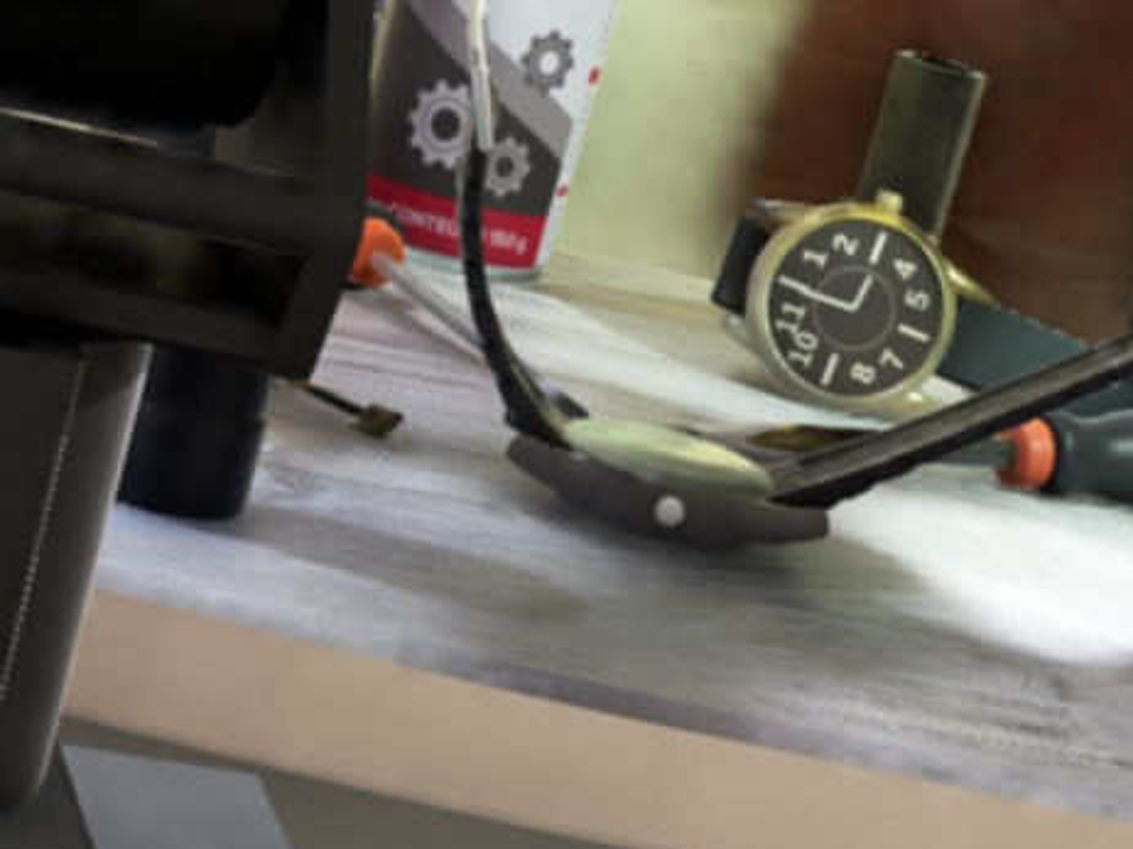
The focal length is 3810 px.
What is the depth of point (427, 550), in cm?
64.2
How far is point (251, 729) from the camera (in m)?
0.588
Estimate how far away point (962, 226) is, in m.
0.992
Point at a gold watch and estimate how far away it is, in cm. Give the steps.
Pixel: (847, 317)
Edge pixels: (817, 404), (938, 251)
Apparent span = √((938 − 817)² + (404 − 251)²) = 195 px
Actual span ≈ 4.4 cm
Depth = focal length × actual span ÷ apparent span = 3810 × 4.4 ÷ 195 = 86.0 cm
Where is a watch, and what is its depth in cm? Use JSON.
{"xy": [692, 509], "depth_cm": 68.4}
